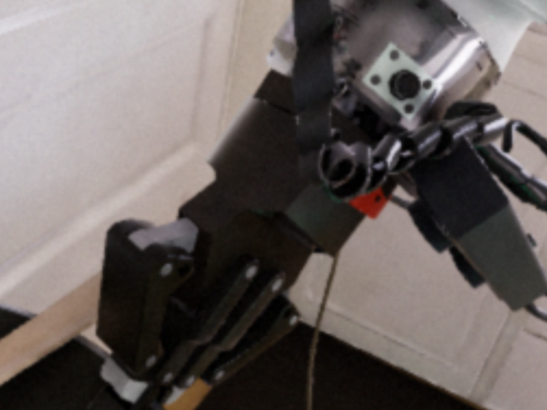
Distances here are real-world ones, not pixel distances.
Measured point to point, point [473, 173] and point [511, 5] are 8.1 cm apart.
Point [389, 121] and point [393, 81] sit about 1.9 cm from each other.
From the viewpoint of this photo, point [511, 5] is 27.7 cm away.
The segment joining point [487, 219] and point [175, 347] has a length of 14.6 cm.
Of point [473, 173] and point [393, 81], the one with the larger depth is point [393, 81].
Weighing point [389, 121] against point [487, 219] for camera distance, the nearer is point [487, 219].
